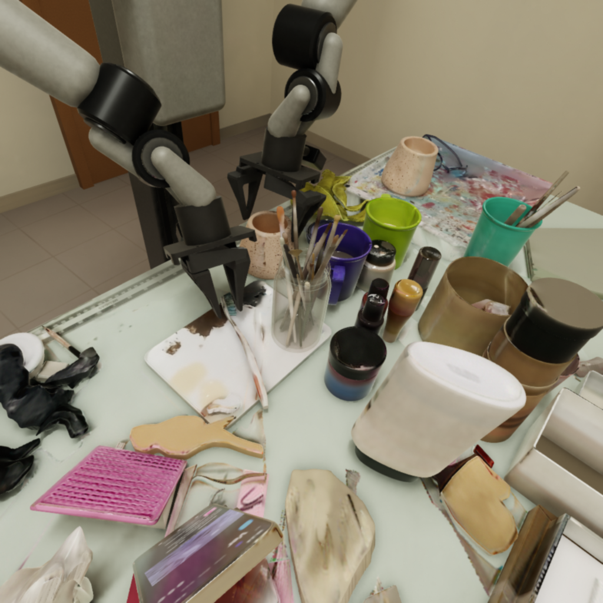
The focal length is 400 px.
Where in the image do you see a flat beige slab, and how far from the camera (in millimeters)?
[324,560], 355 millimeters

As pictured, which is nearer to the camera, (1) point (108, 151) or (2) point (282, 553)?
(2) point (282, 553)

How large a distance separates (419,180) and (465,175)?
189 mm

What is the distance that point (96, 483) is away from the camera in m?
0.355

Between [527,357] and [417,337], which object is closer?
[527,357]

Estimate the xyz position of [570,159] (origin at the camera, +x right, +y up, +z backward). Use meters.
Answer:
(1.247, 0.657, -1.866)

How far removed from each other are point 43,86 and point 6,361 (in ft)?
0.948

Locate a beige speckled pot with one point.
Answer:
(406,174)

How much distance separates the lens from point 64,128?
194.4 cm

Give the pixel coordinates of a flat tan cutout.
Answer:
(174,440)

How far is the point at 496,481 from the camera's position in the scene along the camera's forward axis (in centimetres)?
43.0

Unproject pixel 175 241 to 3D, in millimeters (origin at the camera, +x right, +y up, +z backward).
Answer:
(-338, 161, -1075)

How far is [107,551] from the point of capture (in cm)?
36.0

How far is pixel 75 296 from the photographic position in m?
1.627

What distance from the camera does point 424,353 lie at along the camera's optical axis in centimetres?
30.4

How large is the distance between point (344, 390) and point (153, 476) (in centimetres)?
22.0

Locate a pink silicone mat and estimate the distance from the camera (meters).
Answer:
(104, 496), 0.340 meters

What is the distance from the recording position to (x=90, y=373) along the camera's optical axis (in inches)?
19.12

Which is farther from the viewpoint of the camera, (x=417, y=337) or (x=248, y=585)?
(x=417, y=337)

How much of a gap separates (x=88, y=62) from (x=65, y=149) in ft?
6.618

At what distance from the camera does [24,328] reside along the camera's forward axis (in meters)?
1.491
